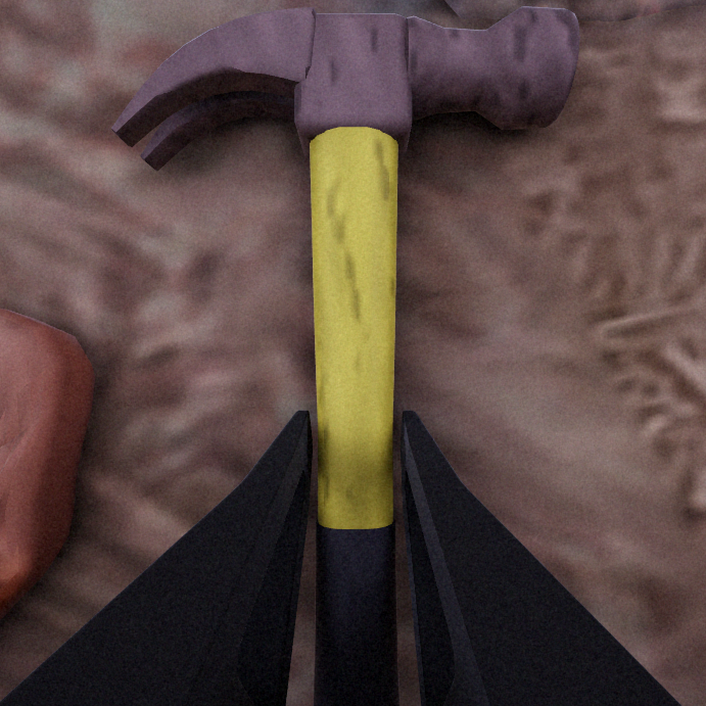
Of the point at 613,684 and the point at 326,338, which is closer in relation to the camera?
the point at 613,684

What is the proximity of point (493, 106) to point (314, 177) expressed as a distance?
0.049 metres

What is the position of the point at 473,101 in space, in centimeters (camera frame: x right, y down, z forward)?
(3.0, -6.3, 10.8)

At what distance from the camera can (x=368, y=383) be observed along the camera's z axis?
0.330ft

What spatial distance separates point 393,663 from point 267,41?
14.8cm

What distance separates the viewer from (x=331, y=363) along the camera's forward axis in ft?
0.332

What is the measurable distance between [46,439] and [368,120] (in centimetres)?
10.7

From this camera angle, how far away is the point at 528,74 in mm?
98

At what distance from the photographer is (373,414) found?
0.101 metres

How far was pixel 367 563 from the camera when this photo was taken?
0.099 metres

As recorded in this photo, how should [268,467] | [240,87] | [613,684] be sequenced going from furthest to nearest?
1. [240,87]
2. [268,467]
3. [613,684]

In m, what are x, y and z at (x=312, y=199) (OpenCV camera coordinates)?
(-0.010, -0.037, 0.105)

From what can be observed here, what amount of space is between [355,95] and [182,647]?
0.107 metres

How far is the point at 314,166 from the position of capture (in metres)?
0.104

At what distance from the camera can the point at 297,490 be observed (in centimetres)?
10.3

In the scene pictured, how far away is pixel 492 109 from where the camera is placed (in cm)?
10.8

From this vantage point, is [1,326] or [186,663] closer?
[186,663]
